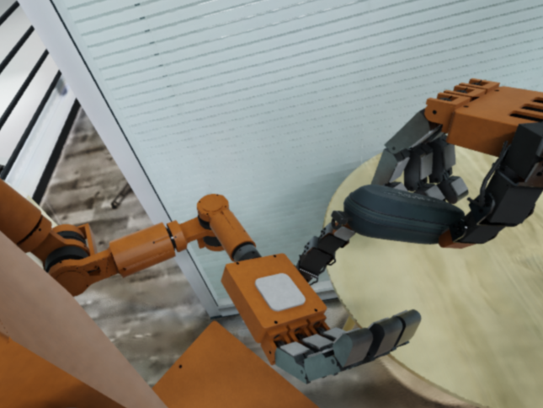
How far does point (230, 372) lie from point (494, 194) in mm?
848

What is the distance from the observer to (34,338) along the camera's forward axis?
0.152 meters

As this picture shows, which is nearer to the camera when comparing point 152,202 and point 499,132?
point 499,132

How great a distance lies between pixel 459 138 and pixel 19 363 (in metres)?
0.437

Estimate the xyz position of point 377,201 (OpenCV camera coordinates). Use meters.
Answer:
(0.114, -0.002, 0.418)

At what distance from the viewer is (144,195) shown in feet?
3.013

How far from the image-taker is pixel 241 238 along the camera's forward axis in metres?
0.612

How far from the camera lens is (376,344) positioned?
390 millimetres

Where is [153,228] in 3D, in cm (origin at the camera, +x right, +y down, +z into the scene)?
(-22.6, 4.8, 66.5)

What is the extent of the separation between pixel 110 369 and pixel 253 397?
2.597ft

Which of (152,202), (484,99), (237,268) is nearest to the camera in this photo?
(484,99)

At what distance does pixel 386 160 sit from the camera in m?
0.506

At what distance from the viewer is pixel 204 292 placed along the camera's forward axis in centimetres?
129.7

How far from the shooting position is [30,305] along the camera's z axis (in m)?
0.200

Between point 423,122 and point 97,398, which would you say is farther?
point 423,122

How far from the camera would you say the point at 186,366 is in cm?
101.8

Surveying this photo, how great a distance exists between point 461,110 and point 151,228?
52.0 centimetres

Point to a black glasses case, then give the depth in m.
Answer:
(383, 212), 0.417 m
